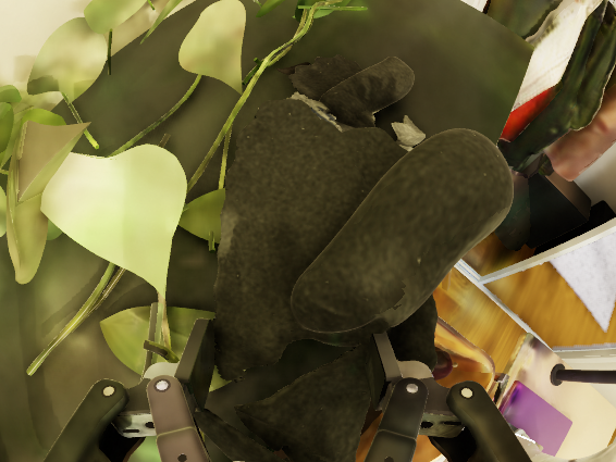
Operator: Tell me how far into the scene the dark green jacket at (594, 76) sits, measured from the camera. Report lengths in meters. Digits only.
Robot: 0.525
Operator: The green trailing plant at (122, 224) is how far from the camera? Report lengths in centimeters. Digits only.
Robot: 13.4
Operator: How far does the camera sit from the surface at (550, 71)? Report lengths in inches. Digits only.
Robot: 23.0
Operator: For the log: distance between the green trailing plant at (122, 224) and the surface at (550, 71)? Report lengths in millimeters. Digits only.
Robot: 1024
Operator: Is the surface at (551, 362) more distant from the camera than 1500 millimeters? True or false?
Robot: False
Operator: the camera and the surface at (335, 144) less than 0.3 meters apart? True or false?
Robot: True
